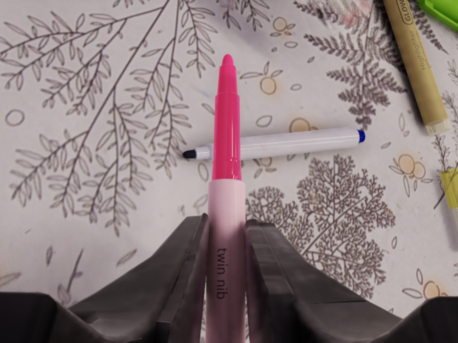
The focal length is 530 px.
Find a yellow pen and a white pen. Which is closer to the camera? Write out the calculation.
Yellow pen: pixel (436, 125), depth: about 26.2 cm
White pen: pixel (308, 140), depth: about 22.8 cm
Depths: 22.8 < 26.2
Closer to the camera: white pen
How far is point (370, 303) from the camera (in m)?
0.086
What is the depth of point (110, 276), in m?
0.189
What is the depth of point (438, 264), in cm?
25.0
